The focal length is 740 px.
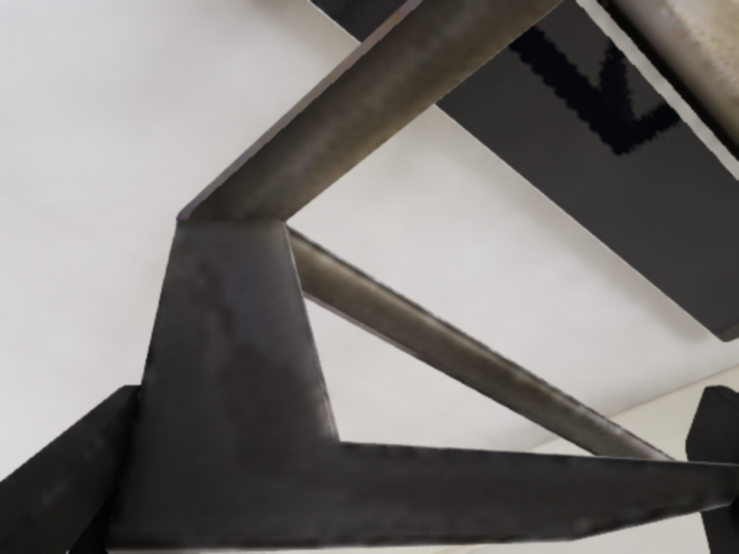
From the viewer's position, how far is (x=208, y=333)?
4.52 inches

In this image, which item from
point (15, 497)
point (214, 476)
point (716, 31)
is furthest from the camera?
point (716, 31)

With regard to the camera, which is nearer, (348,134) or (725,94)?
(348,134)

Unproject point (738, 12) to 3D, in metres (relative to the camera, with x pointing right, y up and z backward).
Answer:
(0.102, 0.073, -0.204)

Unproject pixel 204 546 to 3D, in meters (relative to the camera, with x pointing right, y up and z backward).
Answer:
(-0.021, -0.035, -0.096)

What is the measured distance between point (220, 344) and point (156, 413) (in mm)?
14

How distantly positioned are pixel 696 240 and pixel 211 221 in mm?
216

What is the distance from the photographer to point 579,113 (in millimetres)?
237

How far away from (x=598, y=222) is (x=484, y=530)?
0.20 meters

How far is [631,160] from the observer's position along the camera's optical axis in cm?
25.2

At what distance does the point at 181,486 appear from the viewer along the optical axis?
0.10 m

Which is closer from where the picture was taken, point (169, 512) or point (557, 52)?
point (169, 512)

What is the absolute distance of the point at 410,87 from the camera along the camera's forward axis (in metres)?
0.11

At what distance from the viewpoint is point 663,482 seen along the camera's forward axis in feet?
0.32

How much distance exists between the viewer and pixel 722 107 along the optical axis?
229 mm

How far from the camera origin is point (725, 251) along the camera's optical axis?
287 mm

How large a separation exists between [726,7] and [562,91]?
5.0 cm
